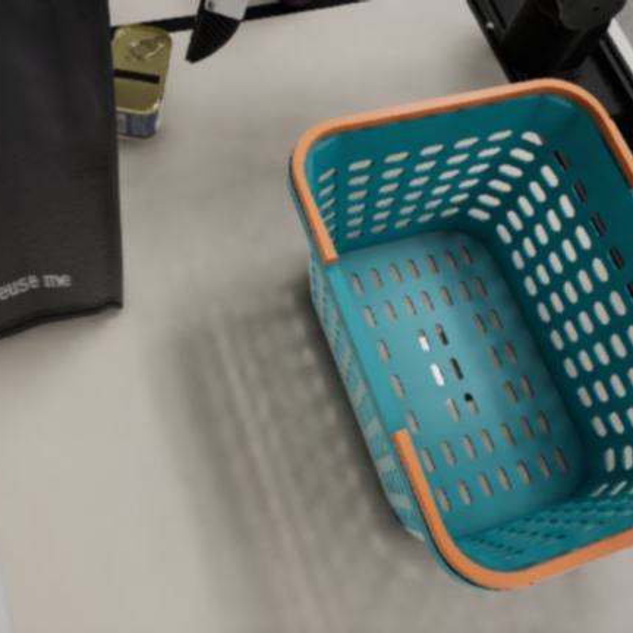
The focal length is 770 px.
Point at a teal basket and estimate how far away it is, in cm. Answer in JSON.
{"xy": [405, 478], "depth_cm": 48.3}
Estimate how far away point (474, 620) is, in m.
0.61
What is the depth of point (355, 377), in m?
0.61
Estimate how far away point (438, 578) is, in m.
0.62
